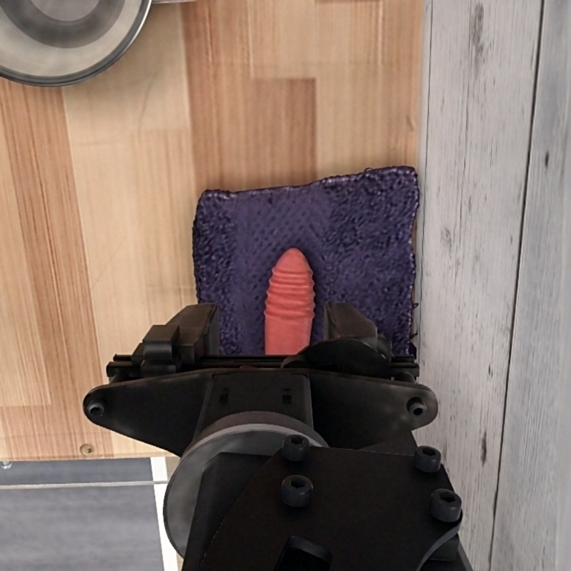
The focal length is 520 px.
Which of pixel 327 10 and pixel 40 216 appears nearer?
pixel 327 10

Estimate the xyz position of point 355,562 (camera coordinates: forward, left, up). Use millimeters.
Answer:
(68, -9, -37)

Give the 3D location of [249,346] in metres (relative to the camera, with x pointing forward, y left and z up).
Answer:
(0.268, 0.019, -0.032)

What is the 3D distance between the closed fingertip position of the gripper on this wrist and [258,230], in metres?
0.06

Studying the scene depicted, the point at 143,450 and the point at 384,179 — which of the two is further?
the point at 143,450

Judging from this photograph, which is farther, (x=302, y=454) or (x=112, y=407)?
(x=112, y=407)

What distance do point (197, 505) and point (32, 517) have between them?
114.6cm

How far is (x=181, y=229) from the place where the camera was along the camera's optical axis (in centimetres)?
26.4

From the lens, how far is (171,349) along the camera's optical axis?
6.31 inches

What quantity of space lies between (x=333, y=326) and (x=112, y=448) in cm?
19.0

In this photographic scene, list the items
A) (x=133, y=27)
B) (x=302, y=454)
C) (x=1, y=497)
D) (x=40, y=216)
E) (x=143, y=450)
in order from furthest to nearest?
1. (x=1, y=497)
2. (x=143, y=450)
3. (x=40, y=216)
4. (x=133, y=27)
5. (x=302, y=454)

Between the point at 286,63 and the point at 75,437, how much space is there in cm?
23.4

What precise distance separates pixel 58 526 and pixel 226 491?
1.14 metres

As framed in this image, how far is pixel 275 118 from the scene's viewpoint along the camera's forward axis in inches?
9.82

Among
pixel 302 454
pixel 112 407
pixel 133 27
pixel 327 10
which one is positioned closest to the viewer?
pixel 302 454

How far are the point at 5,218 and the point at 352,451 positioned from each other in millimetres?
238

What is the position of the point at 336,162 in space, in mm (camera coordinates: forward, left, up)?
(255, -25, 61)

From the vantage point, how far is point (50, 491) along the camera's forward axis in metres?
1.02

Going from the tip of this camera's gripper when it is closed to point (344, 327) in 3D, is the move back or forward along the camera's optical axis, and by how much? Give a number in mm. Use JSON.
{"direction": "back", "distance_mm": 43}

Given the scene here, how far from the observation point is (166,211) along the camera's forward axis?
26.2 cm

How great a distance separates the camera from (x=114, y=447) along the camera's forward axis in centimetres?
30.0

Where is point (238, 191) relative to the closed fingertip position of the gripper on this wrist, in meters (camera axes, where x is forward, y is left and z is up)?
(0.045, 0.016, 0.063)

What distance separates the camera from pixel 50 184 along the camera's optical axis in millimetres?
258

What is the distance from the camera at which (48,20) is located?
0.24 meters

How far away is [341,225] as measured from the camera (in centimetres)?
25.3

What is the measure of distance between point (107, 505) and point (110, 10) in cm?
100.6

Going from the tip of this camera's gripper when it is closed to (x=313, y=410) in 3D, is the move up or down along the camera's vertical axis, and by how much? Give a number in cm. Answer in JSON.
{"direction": "down", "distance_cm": 2.0}
